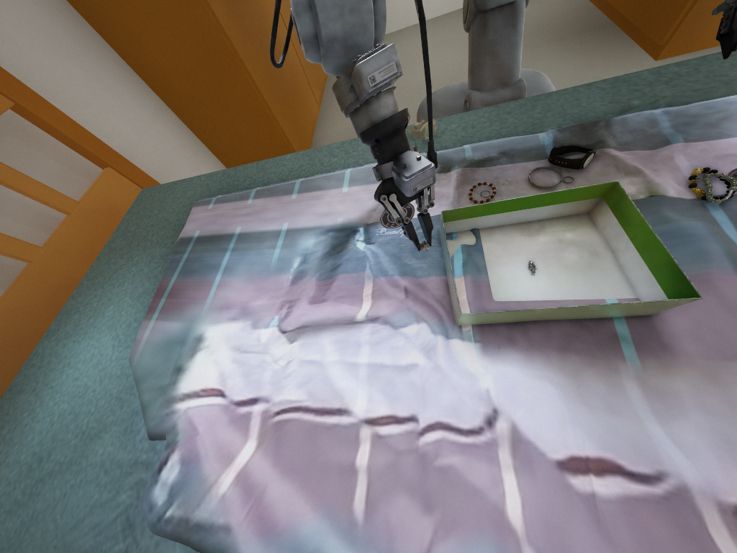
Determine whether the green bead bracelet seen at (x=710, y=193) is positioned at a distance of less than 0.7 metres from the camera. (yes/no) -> yes
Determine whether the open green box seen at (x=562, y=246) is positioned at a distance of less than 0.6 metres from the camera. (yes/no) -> yes
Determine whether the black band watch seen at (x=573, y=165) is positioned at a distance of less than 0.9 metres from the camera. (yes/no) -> yes
